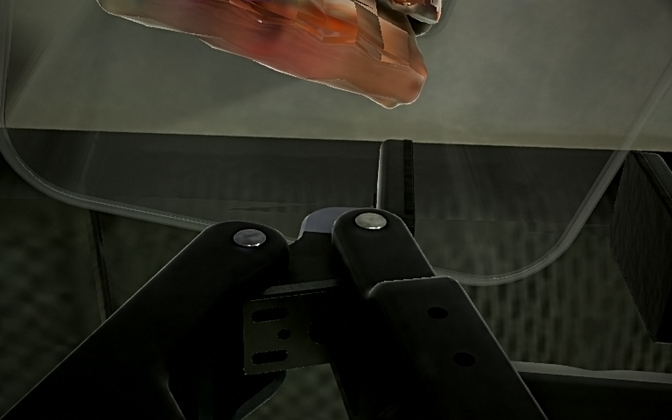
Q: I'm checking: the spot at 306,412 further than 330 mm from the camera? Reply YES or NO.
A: YES
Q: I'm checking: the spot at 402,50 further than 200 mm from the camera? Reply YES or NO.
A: YES
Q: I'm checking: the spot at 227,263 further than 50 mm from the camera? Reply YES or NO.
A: YES
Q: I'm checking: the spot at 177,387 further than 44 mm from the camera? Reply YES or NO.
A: YES
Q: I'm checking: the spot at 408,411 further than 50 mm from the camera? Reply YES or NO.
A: YES
